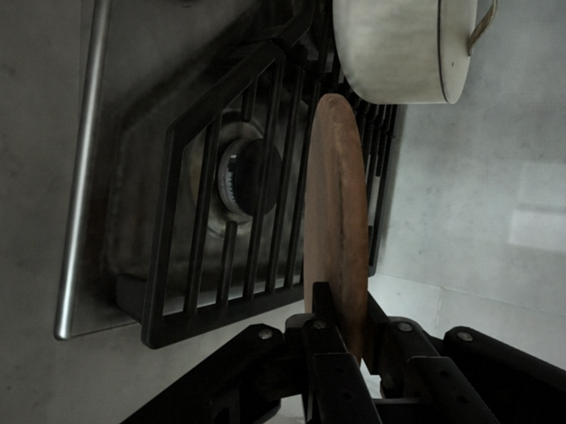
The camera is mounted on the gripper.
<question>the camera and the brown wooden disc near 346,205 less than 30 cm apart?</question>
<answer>Yes.</answer>
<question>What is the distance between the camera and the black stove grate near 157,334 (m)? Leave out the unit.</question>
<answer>0.237</answer>
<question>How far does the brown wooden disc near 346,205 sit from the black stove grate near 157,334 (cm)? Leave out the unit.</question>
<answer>17.0</answer>
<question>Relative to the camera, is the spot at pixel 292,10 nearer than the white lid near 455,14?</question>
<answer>No.</answer>
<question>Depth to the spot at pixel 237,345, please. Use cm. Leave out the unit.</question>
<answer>10.8</answer>
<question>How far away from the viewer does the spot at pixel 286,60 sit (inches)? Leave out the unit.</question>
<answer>13.2</answer>
